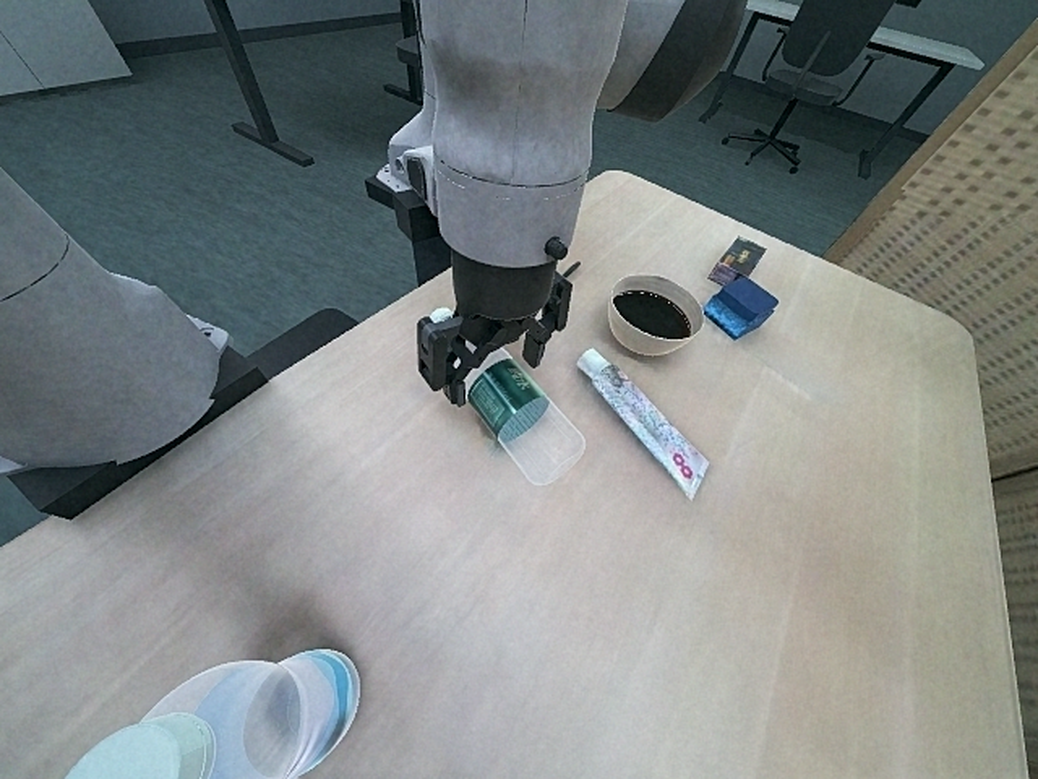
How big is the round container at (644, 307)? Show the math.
Actual size ~ 12.0 cm
Opposite edges: (608, 314), (703, 314)
Apparent size = 703 - 608 = 95 px
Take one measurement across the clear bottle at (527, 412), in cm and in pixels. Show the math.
Actual size ~ 6.0 cm
Opposite edges: (498, 439), (546, 396)
Apparent size = sqrt((546 - 498)**2 + (439 - 396)**2) = 64 px
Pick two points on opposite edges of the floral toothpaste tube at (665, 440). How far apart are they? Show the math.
Actual size ~ 15.2 cm
Opposite edges: (604, 368), (700, 482)
Apparent size = sqrt((700 - 604)**2 + (482 - 368)**2) = 149 px
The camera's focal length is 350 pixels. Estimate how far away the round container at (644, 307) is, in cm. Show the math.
Depth = focal length * actual size / apparent size = 350 * 12.0 / 95 = 44.2 cm
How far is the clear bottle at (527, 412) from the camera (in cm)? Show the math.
Depth = focal length * actual size / apparent size = 350 * 6.0 / 64 = 32.8 cm
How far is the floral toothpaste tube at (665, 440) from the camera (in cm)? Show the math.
Depth = focal length * actual size / apparent size = 350 * 15.2 / 149 = 35.7 cm
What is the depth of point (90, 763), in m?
0.100
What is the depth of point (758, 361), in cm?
47.4
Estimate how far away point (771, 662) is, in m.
0.278
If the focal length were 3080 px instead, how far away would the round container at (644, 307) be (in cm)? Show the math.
Depth = focal length * actual size / apparent size = 3080 * 12.0 / 95 = 389.1 cm
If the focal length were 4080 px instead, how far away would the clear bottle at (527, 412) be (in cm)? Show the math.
Depth = focal length * actual size / apparent size = 4080 * 6.0 / 64 = 382.5 cm
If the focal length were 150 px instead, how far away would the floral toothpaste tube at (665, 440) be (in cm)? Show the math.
Depth = focal length * actual size / apparent size = 150 * 15.2 / 149 = 15.3 cm
